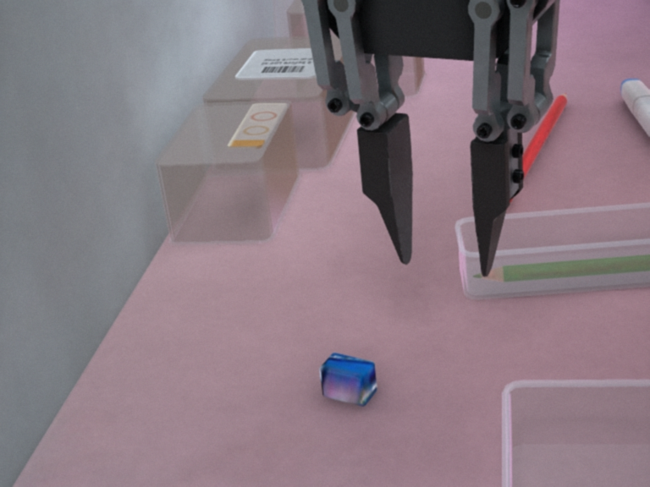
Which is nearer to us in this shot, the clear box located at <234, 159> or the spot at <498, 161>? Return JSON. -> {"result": "spot at <498, 161>"}
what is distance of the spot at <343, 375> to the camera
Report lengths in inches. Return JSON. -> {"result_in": 17.7}
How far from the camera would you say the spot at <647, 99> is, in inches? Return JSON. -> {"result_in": 26.5}
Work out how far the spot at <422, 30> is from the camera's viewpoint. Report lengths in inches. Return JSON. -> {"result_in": 15.6}
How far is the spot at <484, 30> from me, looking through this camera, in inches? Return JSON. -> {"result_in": 14.9}
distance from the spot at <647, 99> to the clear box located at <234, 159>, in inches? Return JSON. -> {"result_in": 10.1}
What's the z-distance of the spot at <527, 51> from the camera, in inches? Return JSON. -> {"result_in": 14.9}
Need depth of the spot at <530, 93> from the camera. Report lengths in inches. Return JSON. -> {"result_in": 15.4}
